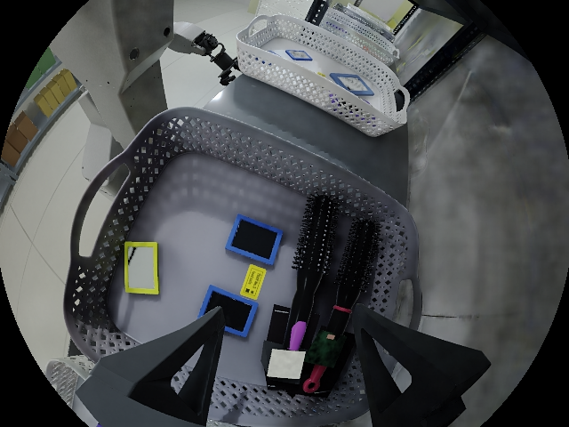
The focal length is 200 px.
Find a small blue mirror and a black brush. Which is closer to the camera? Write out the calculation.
Small blue mirror: pixel (262, 244), depth ≈ 21.2 cm
Black brush: pixel (327, 342), depth ≈ 17.6 cm
Comparison: 17.6 < 21.2
Answer: black brush
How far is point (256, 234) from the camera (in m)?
0.213
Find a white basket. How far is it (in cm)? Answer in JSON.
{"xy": [301, 78], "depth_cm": 26.1}
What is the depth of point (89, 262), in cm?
11.6
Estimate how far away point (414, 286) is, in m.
0.186
